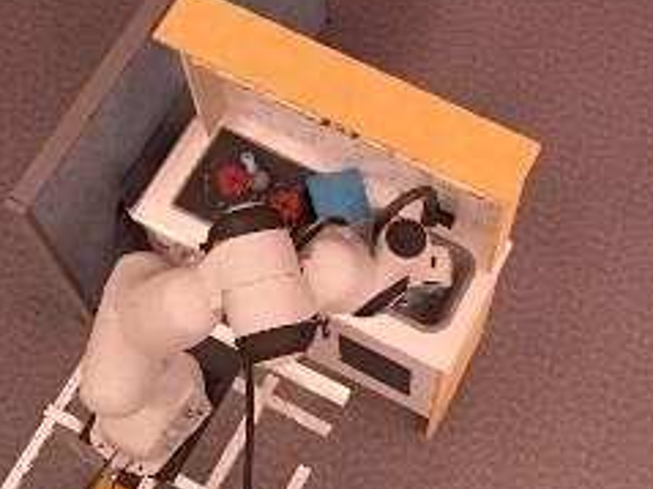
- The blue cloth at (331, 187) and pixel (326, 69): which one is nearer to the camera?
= pixel (326, 69)
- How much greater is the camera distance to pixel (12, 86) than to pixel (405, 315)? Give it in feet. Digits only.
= 2.8
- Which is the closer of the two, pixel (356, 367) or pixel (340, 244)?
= pixel (340, 244)
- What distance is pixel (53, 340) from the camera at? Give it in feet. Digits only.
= 9.7
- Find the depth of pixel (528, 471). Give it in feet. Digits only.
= 9.2
